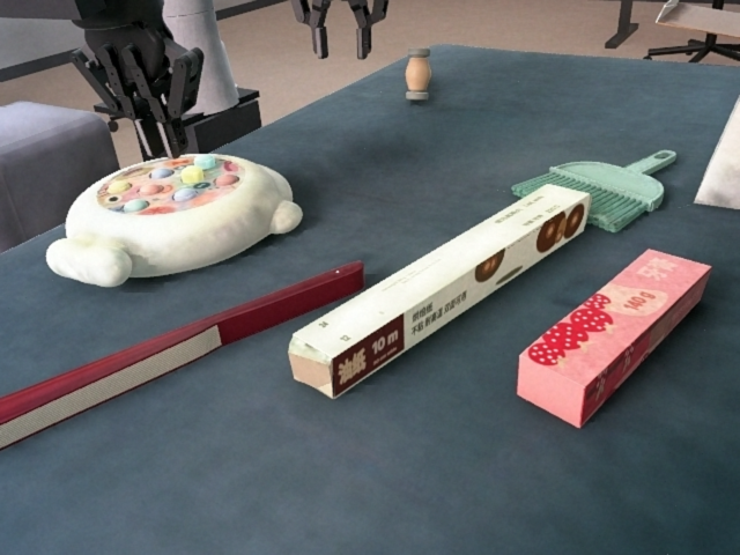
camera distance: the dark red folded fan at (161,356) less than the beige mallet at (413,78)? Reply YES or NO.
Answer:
YES.
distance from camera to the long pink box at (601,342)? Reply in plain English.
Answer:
The depth at the long pink box at (601,342) is 421 mm.
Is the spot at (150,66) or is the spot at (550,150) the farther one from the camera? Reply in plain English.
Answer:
Between the spot at (150,66) and the spot at (550,150), the more distant from the lens is the spot at (550,150).
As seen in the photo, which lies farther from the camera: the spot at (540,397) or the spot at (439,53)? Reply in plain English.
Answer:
For the spot at (540,397) versus the spot at (439,53), the deeper object is the spot at (439,53).
